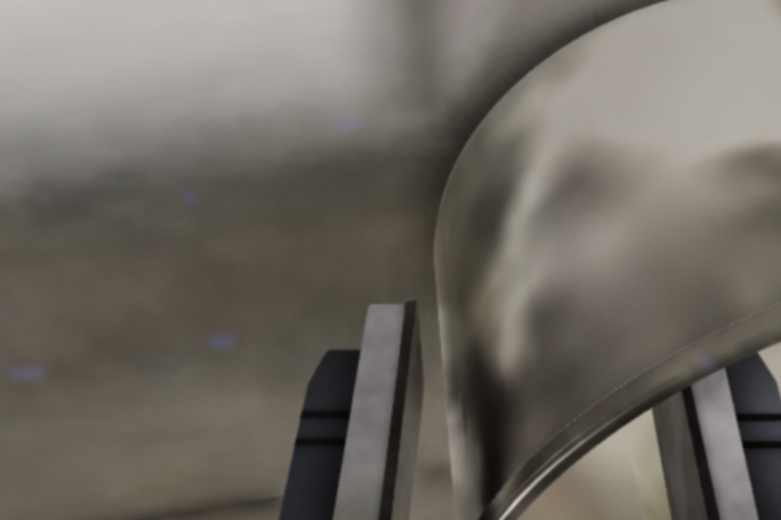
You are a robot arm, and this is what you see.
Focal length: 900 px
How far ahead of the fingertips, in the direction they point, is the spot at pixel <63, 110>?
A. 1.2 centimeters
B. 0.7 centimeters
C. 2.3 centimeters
C
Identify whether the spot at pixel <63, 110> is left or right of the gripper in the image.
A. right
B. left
B
